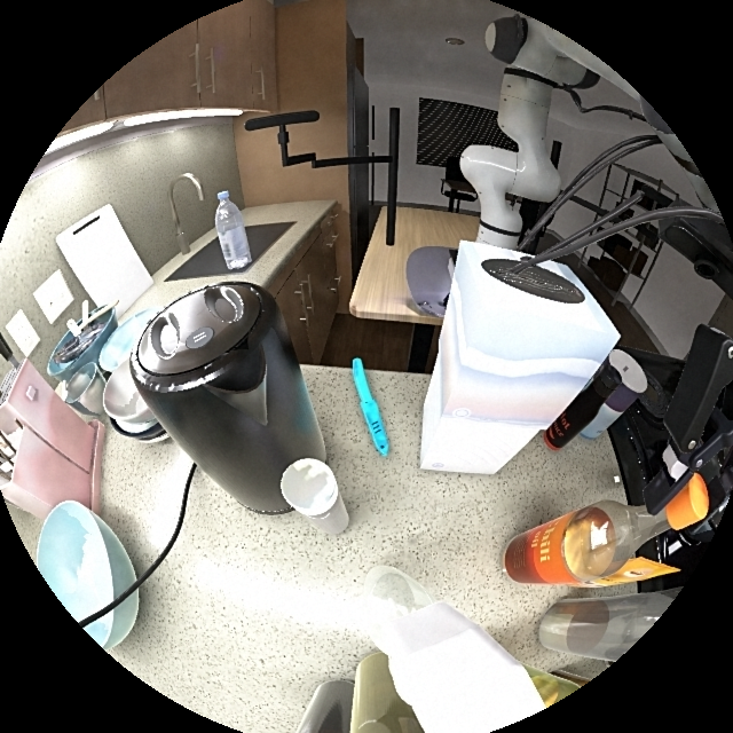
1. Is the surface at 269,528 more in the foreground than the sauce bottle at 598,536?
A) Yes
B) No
B
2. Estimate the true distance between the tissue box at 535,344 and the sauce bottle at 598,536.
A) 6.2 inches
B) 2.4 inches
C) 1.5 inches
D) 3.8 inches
A
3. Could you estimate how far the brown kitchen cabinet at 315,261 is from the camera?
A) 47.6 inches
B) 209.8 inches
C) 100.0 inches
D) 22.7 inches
A
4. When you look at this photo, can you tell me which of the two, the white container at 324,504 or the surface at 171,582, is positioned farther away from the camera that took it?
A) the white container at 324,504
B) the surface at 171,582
B
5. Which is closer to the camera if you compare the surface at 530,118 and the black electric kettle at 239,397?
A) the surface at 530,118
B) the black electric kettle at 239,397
B
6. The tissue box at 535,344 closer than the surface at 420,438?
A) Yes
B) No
A
